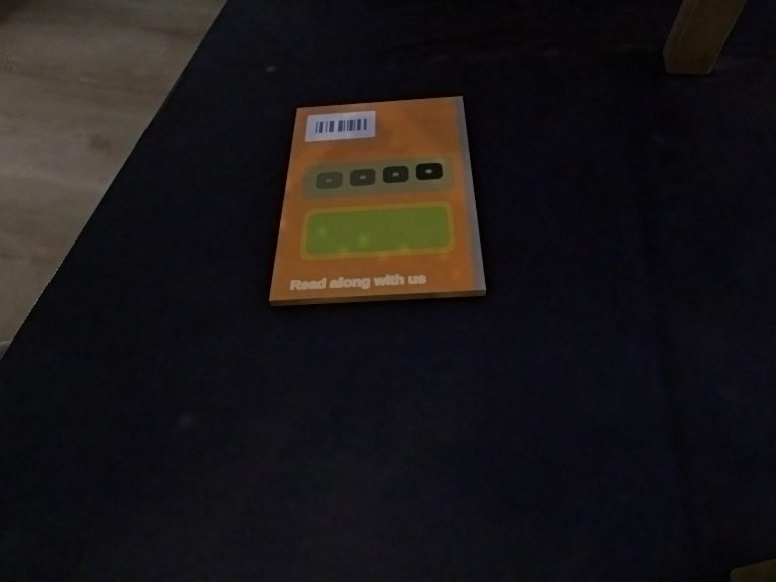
What's the actual width of the picture book located at 361,179? Answer in centimetres. No need to be exact.
=> Roughly 14 cm
Report the depth value at the picture book located at 361,179. Answer in centimetres. No need to be exact.
=> Roughly 40 cm
